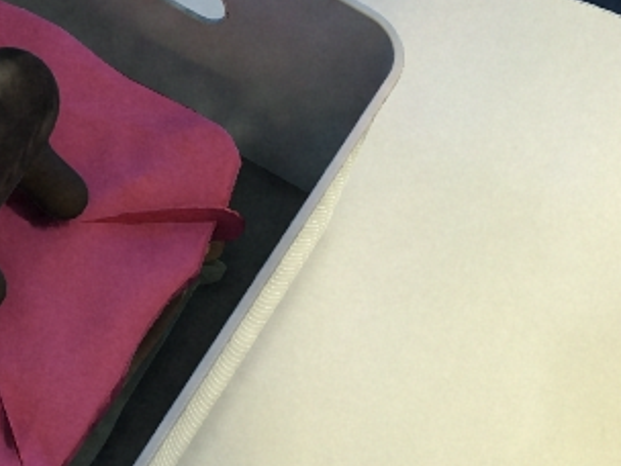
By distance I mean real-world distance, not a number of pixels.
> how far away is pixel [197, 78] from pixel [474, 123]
17.0 centimetres.
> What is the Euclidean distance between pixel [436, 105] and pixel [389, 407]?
18.6 centimetres.
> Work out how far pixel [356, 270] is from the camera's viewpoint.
80.8 centimetres.
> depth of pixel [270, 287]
69.0 centimetres.
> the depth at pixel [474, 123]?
86.2 centimetres.
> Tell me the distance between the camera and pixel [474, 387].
78.7 centimetres.
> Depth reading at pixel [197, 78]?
78.7 centimetres.
